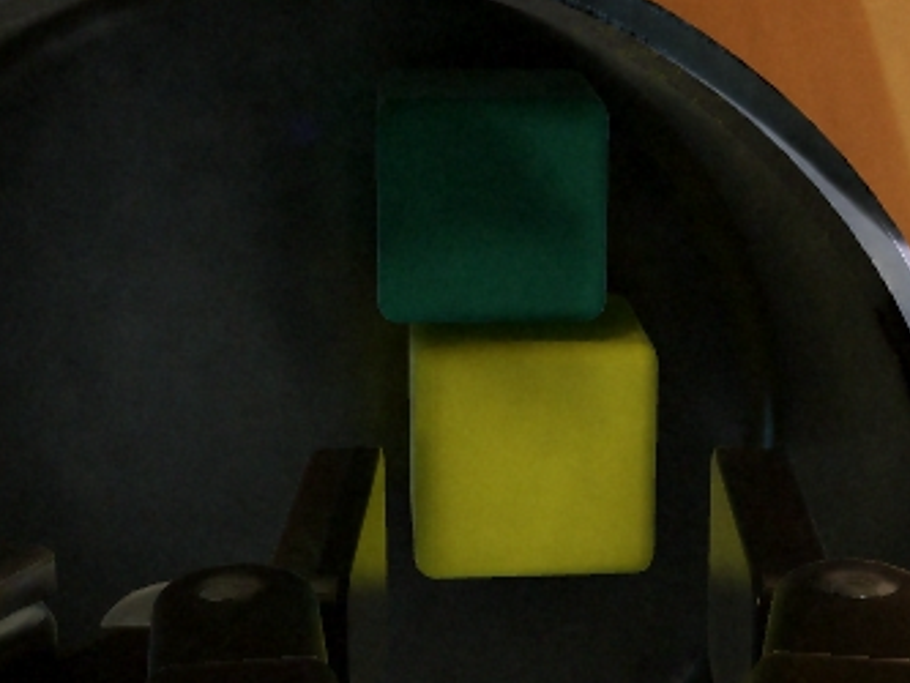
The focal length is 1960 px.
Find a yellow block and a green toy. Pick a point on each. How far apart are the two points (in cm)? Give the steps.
Yellow block: at (531, 405), depth ≈ 20.6 cm
Green toy: at (515, 252), depth ≈ 20.3 cm
Gap across the image ≈ 1.6 cm
Depth gap = 20.6 - 20.3 = 0.3 cm
Straight-line distance = √(gap across the image² + depth gap²) = √(1.6² + 0.3²) = 1.6 cm
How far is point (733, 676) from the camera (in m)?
0.165
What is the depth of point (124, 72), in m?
0.222
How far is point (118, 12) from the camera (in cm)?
22.0
